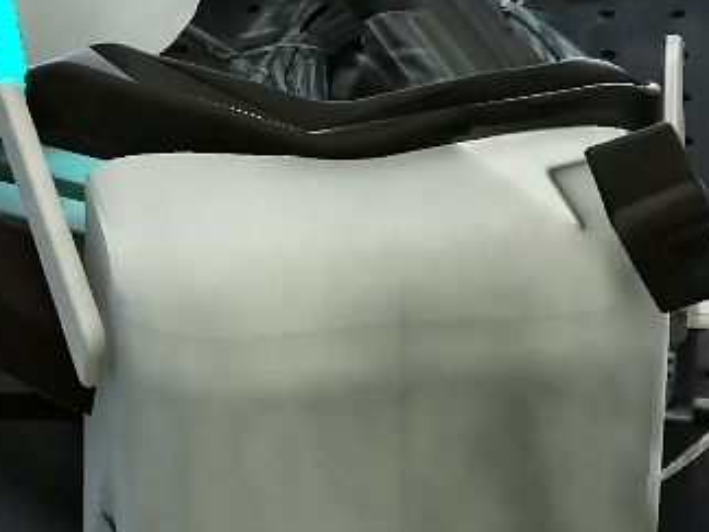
[request] Camera-to-pixel [524, 421] range? [feet] Roughly is fine. Format: JSON
[reply] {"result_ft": 5}
[request] Compute the depth of pixel [9, 261] in camera coordinates. [feet] Roughly is fine. Format: JSON
[reply] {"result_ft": 5}
[request] What's the distance from my viewpoint to the headset located at [362, 351]? [feet] Roughly is fine. Format: JSON
[reply] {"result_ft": 5}
[request] Find the depth of pixel [147, 198]. [feet] Roughly is fine. Format: JSON
[reply] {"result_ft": 5}
[request] Depth reading at pixel [631, 95]? [feet] Roughly is fine. Format: JSON
[reply] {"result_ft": 5}
[request] Find the depth of pixel [397, 178]. [feet] Roughly is fine. Format: JSON
[reply] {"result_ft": 5}
